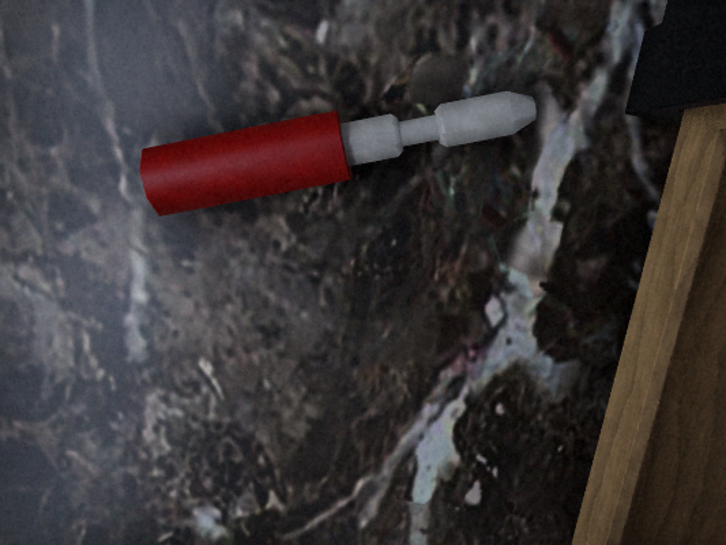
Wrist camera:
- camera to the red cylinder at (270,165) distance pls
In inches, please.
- Estimated at 4.6 in.
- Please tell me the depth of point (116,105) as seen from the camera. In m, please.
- Roughly 0.129 m from the viewpoint.
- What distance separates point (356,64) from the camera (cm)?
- Close to 12.6 cm.
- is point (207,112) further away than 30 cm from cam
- no
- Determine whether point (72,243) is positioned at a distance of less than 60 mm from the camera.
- no
